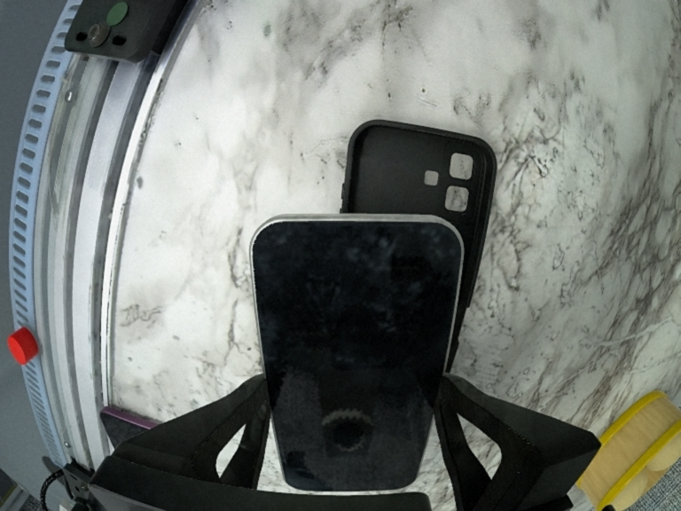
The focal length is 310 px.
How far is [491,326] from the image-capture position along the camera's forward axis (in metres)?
0.176

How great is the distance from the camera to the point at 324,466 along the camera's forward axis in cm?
13.0

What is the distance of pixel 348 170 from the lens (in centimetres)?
13.8

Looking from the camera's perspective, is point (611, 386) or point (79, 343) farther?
point (611, 386)

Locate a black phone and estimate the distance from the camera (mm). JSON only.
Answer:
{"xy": [343, 290], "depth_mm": 103}

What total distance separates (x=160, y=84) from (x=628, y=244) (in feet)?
1.069

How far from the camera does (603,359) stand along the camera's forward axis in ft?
0.625

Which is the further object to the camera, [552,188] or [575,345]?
[575,345]

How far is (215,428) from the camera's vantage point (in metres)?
0.068

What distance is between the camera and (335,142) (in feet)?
0.482

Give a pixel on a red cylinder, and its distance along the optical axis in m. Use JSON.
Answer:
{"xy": [27, 349], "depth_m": 0.162}

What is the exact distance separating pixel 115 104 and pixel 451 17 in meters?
0.196

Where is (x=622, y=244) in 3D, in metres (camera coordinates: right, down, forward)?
(0.205, -0.008, 0.164)

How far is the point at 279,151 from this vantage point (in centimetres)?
14.7

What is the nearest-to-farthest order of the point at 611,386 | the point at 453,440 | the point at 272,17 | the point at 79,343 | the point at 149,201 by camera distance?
the point at 453,440 → the point at 272,17 → the point at 149,201 → the point at 79,343 → the point at 611,386

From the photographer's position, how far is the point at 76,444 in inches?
8.29

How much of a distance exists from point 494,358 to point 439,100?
16.1 centimetres

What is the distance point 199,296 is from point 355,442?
0.114 m

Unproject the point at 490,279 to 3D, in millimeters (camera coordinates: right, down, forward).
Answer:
(87, 14, 167)
